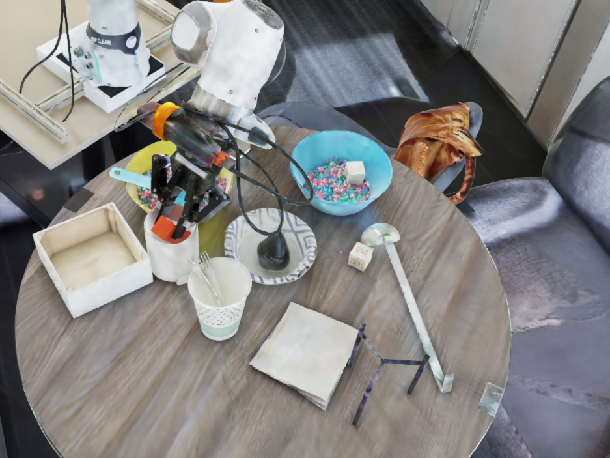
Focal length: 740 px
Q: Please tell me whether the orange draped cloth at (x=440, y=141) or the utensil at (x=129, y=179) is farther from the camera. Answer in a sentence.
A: The orange draped cloth sits farther back.
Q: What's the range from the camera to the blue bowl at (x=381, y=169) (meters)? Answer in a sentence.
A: Its depth is about 1.29m.
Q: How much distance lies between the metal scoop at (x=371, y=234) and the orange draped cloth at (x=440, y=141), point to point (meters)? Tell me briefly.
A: Approximately 0.59m.
